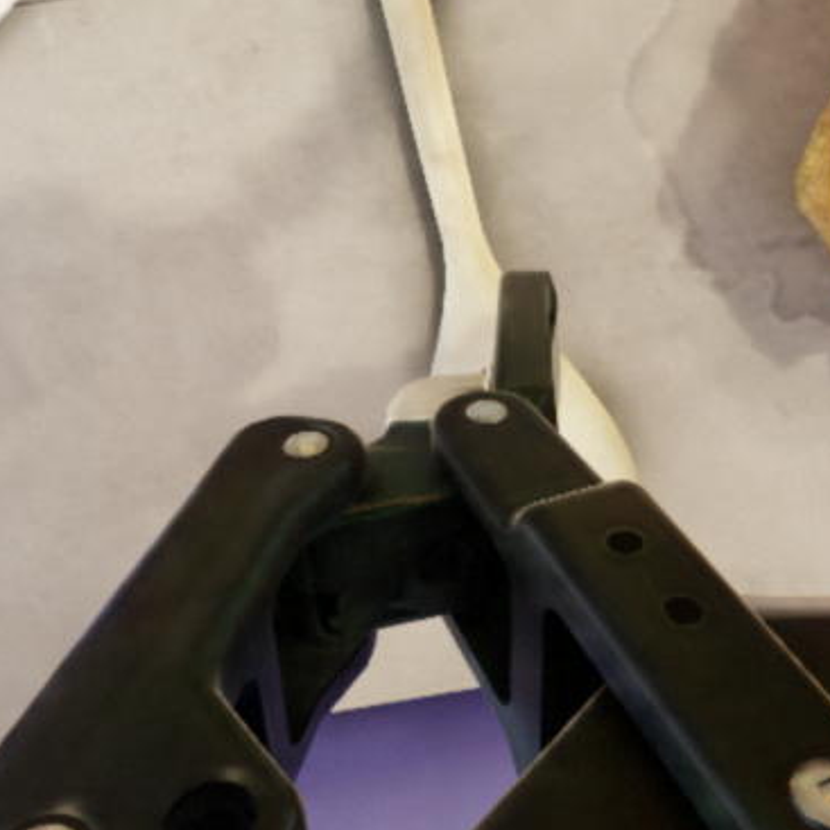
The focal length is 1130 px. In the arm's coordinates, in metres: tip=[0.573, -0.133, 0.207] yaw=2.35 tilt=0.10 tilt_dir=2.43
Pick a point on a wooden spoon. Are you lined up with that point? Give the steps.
Wooden spoon: pixel (467, 277)
Where the gripper would land: (612, 101)
Error right in the picture ≈ -0.037 m
Error up in the picture ≈ -0.041 m
Picture right, in the arm's axes = (cos(yaw), sin(yaw)) = (cos(2.35), sin(2.35)) = (-0.703, 0.711)
Picture up, in the arm's axes = (-sin(yaw), cos(yaw)) = (-0.711, -0.703)
Move = error right × picture right + error up × picture up = -0.037 × (-0.703, 0.711) + (-0.041) × (-0.711, -0.703) = (0.055, 0.003) m
New position = tip + move = (0.573, -0.133) + (0.055, 0.003) = (0.628, -0.130) m
Length of the move = √(0.055² + 0.003²) = 0.055 m
Lined up (within 0.02 m)? 0.055 ≥ 0.02, so no
